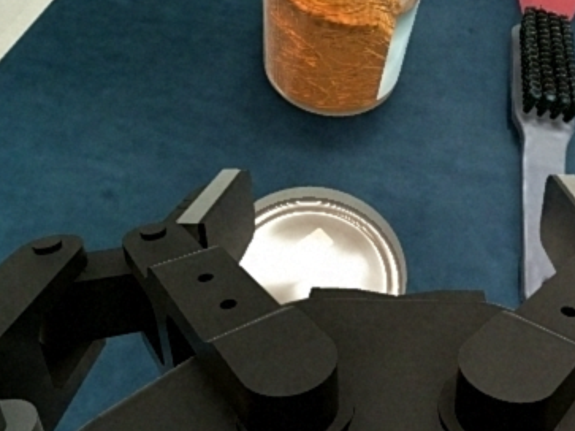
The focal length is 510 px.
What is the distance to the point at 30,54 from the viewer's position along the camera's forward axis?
0.987 feet

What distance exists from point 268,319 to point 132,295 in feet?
0.162

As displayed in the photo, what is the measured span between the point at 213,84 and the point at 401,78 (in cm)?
11.1

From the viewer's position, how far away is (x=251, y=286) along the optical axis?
8.3cm

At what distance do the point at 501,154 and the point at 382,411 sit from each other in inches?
9.65

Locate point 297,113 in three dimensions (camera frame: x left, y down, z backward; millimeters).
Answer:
(-7, -58, -286)

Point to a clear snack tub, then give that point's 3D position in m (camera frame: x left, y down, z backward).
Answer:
[339, 18], at (-0.024, -0.089, -0.222)

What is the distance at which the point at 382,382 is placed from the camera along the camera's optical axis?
6.9 centimetres

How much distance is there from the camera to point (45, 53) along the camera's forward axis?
0.302 meters

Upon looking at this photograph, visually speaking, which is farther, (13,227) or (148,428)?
(13,227)

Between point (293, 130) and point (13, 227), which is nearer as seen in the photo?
point (13, 227)

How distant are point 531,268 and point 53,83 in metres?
0.263

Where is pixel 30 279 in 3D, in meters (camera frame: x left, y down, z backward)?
(0.044, 0.011, -0.101)

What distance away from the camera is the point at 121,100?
0.941 feet

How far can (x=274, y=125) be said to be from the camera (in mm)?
281

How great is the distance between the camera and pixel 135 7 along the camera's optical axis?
324 millimetres

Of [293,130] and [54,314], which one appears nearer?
[54,314]

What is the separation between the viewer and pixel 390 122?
0.934ft
